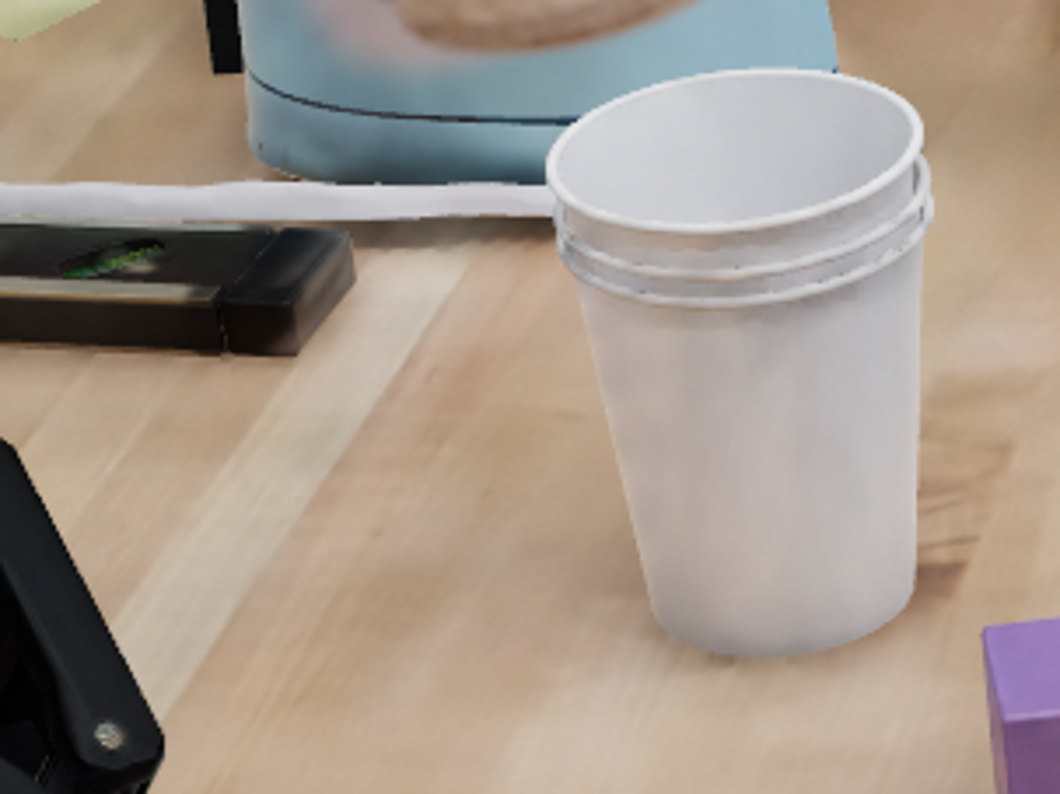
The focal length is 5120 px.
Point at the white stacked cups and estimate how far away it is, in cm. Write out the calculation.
Location: (750, 512)
Edge pixels: (616, 452), (919, 417)
Size in the image = sqrt((919 - 616)**2 + (452 - 417)**2) = 305 px
Actual size ~ 6.4 cm
Depth = focal length * actual size / size in the image = 5120 * 6.4 / 305 = 107.4 cm
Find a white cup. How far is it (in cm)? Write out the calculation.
Location: (774, 131)
Edge pixels: (546, 169), (912, 169)
Size in the image = 912 - 546 = 366 px
Actual size ~ 7.9 cm
Depth = focal length * actual size / size in the image = 5120 * 7.9 / 366 = 110.5 cm
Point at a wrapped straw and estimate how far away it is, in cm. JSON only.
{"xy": [393, 197], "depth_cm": 128.7}
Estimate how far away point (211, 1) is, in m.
1.409
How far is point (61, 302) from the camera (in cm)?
124.8
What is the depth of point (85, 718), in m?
0.680
